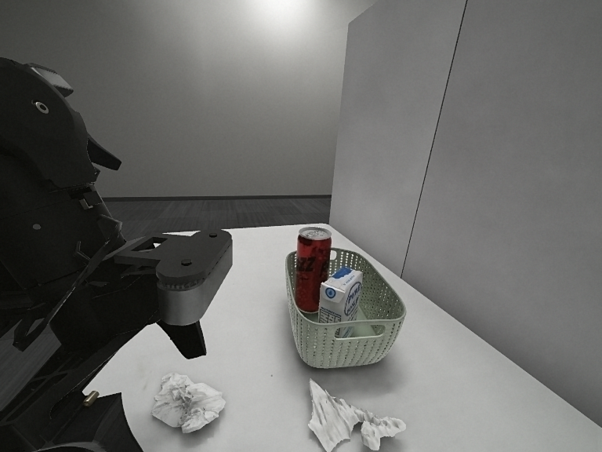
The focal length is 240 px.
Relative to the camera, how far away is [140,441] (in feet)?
0.788

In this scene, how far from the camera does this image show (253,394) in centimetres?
29.1

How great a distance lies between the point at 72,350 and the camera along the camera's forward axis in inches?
5.96

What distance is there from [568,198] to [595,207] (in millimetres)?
27

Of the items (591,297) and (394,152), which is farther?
(394,152)

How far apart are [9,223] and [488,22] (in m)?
0.620

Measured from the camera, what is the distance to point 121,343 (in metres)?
0.153

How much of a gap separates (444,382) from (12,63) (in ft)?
1.604

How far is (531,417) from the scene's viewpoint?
0.925 ft

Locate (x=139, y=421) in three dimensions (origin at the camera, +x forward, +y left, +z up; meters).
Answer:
(0.257, 0.173, -0.208)

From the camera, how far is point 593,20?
28.2 centimetres

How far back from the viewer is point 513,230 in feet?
1.204

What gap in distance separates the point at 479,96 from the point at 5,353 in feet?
6.772

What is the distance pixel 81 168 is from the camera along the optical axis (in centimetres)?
15.0

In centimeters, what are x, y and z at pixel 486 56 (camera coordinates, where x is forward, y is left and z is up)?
(39.5, -30.4, 27.7)

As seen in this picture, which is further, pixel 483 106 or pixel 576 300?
pixel 483 106

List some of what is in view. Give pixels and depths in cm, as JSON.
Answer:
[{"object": "green basket", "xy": [371, 348], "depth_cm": 30.4}, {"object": "white crumpled tissue", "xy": [192, 412], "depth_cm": 24.9}]

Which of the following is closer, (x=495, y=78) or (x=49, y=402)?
(x=49, y=402)
